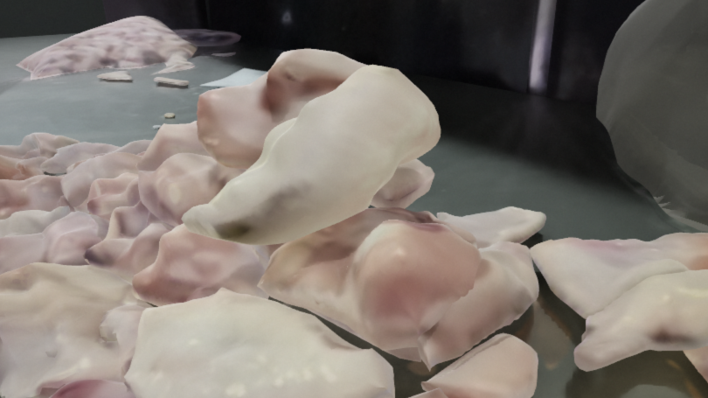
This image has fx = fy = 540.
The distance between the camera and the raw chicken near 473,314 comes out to 6.0 inches.
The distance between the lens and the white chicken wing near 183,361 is 5.6 inches.
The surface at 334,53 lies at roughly 7.9 inches from the camera.
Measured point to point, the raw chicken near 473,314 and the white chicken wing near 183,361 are 3.2 inches apart.
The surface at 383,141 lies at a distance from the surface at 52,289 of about 5.0 inches.
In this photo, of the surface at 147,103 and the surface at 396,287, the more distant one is the surface at 147,103.
